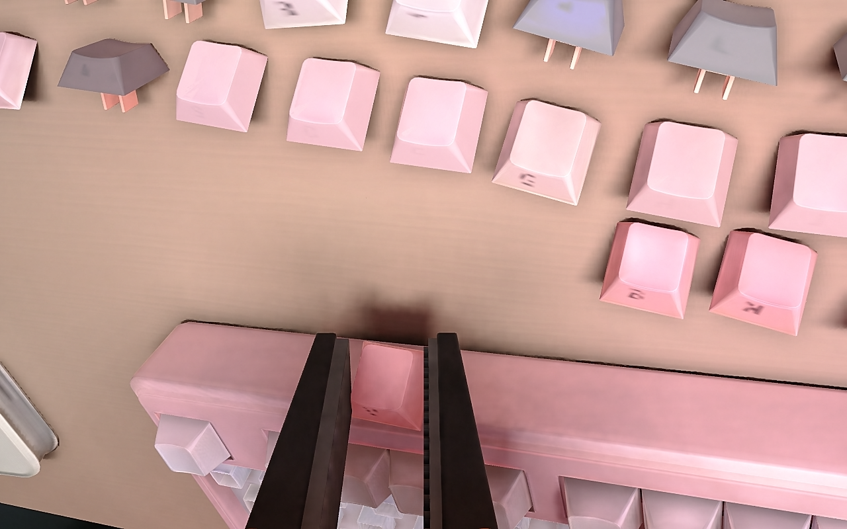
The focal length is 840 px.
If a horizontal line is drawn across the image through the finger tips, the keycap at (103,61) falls above it.
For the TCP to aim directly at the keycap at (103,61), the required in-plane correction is 6.4 cm left and 6.6 cm up.
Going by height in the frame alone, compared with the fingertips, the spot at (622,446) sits lower.
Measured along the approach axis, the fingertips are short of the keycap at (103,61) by 2.9 cm.
